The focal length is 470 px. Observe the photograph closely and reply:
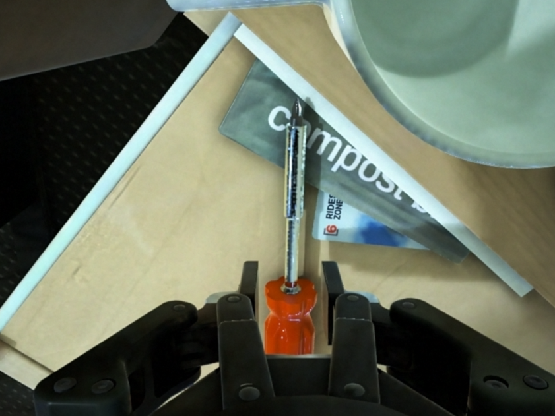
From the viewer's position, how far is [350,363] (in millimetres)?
121

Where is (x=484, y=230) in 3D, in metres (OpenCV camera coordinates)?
(0.098, 0.011, 0.225)

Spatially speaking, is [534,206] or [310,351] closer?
[534,206]

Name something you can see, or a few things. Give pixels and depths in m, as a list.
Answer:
- screwdriver [290,312]: 0.248 m

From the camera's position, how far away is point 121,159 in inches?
9.74

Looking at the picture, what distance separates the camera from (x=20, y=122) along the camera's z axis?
856 millimetres

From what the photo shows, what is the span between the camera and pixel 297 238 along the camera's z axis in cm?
24.6

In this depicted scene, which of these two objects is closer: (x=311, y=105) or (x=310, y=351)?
(x=311, y=105)

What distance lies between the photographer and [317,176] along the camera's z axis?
0.245 metres

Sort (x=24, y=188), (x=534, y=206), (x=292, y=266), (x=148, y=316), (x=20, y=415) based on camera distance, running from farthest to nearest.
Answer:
(x=20, y=415)
(x=24, y=188)
(x=292, y=266)
(x=534, y=206)
(x=148, y=316)

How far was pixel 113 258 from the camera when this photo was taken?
0.877 ft

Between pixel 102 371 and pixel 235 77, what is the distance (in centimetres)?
15.2

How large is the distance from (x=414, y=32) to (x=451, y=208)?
8.2 cm

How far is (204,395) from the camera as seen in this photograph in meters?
0.119

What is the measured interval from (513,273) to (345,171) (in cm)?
11.4

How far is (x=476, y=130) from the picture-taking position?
12.1cm

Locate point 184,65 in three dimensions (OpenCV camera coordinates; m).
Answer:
(-0.174, -0.267, 0.883)

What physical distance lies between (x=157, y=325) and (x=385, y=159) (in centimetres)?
14.3
